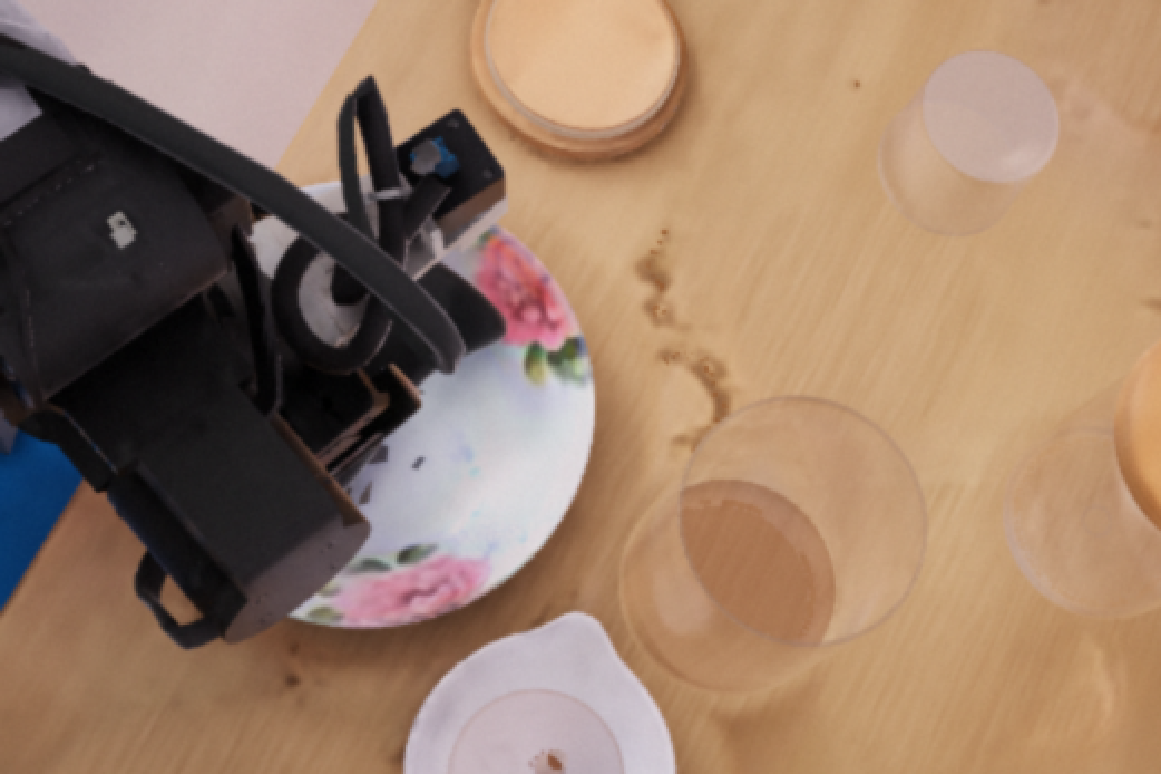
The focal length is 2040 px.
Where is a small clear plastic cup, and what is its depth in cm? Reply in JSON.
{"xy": [928, 150], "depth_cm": 94.3}
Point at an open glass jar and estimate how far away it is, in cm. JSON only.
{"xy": [798, 581], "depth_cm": 93.7}
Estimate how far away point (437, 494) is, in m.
0.906
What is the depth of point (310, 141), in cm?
94.6
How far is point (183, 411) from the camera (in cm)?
59.5
